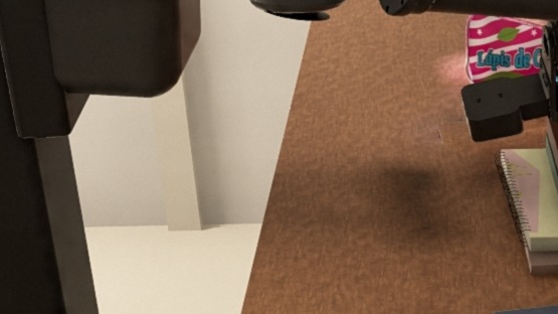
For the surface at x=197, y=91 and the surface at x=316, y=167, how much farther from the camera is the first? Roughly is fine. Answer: Roughly 4 feet.
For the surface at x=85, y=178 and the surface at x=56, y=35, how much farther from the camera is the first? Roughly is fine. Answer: Roughly 5 feet.
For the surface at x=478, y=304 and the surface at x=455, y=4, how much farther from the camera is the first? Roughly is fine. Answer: Roughly 1 foot.
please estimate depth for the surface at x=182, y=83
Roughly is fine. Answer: I'd estimate 10 feet.
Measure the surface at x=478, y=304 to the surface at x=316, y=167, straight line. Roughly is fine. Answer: That's roughly 1 foot.
